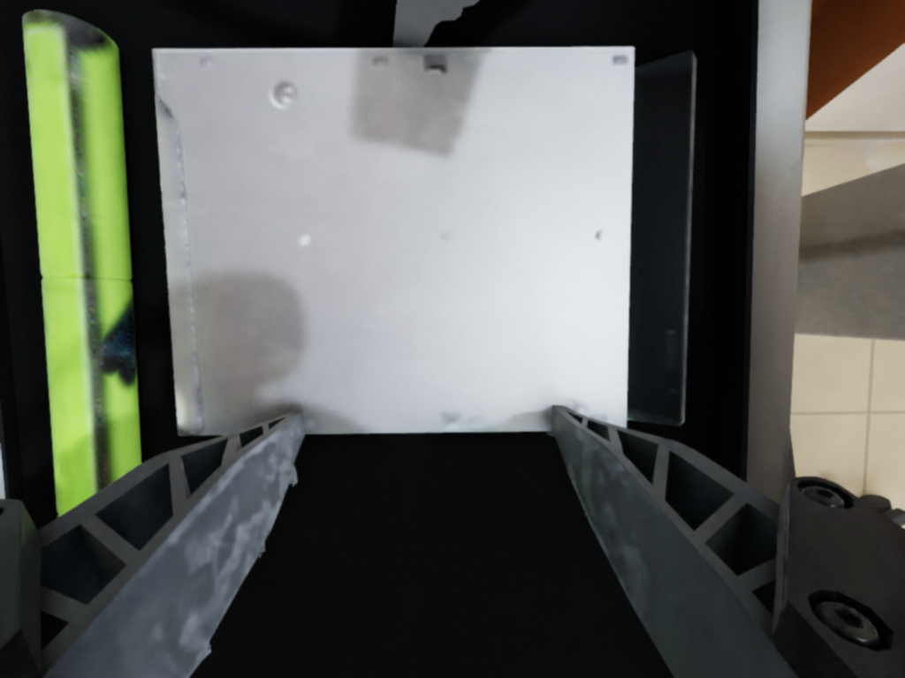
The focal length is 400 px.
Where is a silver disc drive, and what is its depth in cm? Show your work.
Location: (498, 268)
Endpoints: (164, 242), (691, 238)
Size in the image = sqrt((691 - 164)^2 + (242 - 238)^2) = 527 px
True size ≈ 14.3 cm
Distance = focal length * true size / size in the image = 400 * 14.3 / 527 = 10.9 cm
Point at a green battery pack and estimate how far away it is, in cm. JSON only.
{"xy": [103, 352], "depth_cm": 10.9}
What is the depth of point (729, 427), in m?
0.119
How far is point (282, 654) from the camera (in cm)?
13.0
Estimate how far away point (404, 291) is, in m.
0.110
